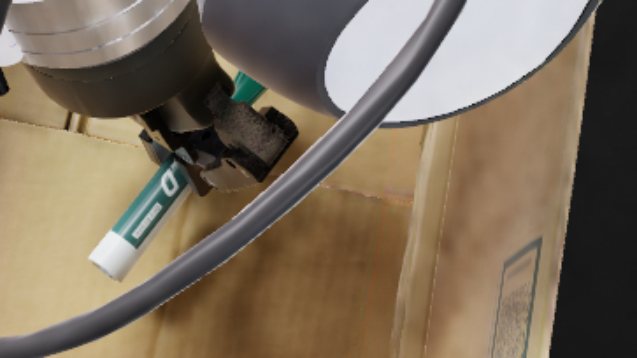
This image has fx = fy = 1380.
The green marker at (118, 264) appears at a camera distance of 58.9 cm.
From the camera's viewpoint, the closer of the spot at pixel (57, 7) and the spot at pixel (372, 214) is the spot at pixel (57, 7).
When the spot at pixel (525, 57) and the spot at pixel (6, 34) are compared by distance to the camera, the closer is the spot at pixel (525, 57).
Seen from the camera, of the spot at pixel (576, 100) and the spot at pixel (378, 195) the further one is the spot at pixel (378, 195).
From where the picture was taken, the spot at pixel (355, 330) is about 63.3 cm away.
